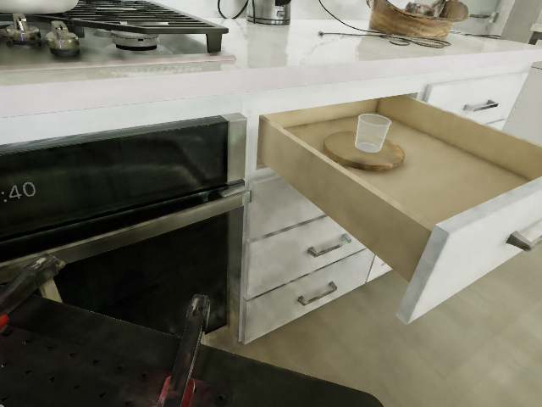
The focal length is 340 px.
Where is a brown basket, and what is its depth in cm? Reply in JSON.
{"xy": [384, 13], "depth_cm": 108.9}
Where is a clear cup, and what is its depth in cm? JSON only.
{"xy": [375, 127], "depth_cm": 69.7}
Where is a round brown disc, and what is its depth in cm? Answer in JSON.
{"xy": [345, 153], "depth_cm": 72.2}
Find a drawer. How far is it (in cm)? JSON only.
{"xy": [339, 274], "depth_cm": 115.9}
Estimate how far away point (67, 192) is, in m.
0.520
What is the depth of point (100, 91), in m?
0.468
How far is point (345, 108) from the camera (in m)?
0.938
